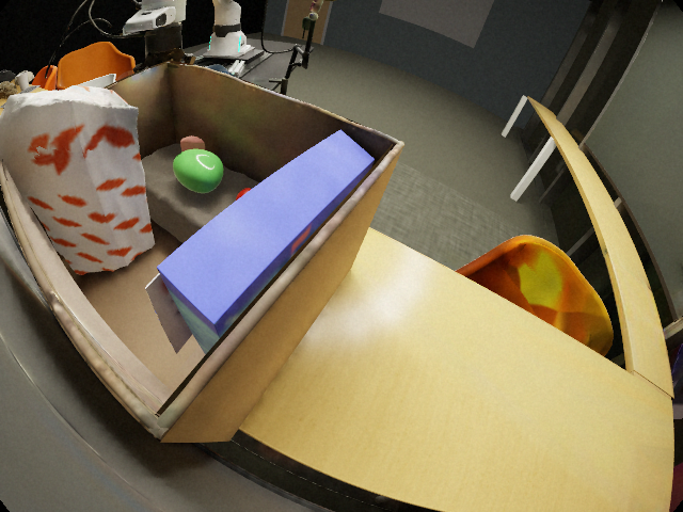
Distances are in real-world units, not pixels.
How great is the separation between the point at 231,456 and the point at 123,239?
2.821 feet

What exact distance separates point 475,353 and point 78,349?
539 millimetres

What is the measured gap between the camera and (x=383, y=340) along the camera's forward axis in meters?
0.442

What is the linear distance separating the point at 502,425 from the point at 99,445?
21.00 inches

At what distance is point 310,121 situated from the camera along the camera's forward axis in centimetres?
33.7

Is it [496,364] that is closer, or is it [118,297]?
[118,297]

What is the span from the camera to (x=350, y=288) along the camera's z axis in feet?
1.606

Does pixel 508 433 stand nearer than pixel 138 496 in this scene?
No

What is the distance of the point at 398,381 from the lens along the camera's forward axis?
40.5cm

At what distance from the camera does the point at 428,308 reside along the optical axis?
0.499 meters

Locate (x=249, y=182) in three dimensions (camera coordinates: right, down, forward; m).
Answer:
(-0.151, -0.120, 0.447)

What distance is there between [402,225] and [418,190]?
17.92 inches

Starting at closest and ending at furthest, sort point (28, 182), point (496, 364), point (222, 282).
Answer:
point (222, 282) → point (28, 182) → point (496, 364)

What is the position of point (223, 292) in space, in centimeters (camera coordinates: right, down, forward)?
(-7.8, 2.4, 18.0)

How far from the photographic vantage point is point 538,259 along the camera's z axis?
634 mm

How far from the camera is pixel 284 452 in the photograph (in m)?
0.308

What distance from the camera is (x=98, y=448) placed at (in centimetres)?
9.9

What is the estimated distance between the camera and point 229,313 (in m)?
0.183

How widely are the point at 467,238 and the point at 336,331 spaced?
66.29 inches

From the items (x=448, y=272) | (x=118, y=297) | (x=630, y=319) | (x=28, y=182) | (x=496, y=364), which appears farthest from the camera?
(x=630, y=319)

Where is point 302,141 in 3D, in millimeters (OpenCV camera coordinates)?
(-52, -154, 365)

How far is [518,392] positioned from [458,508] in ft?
0.789
